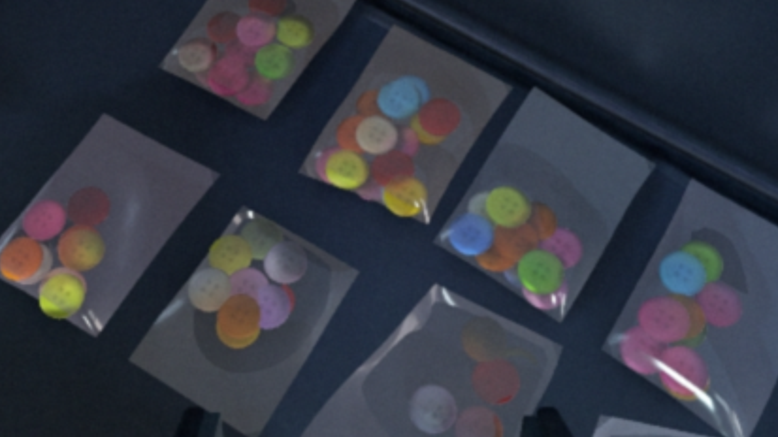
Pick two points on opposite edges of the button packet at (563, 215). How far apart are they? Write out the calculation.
Real size ≈ 4.9 cm
Endpoints: (484, 164), (606, 243)
Size in the image = √((606 − 484)² + (243 − 164)²) = 145 px
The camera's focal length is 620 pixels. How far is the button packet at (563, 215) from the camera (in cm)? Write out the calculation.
Depth = focal length × real size ÷ size in the image = 620 × 4.9 ÷ 145 = 21.0 cm
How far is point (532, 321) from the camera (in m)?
0.205
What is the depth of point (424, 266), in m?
0.212
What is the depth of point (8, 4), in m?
0.251
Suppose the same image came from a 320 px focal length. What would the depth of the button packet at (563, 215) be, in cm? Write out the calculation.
Depth = focal length × real size ÷ size in the image = 320 × 4.9 ÷ 145 = 10.8 cm
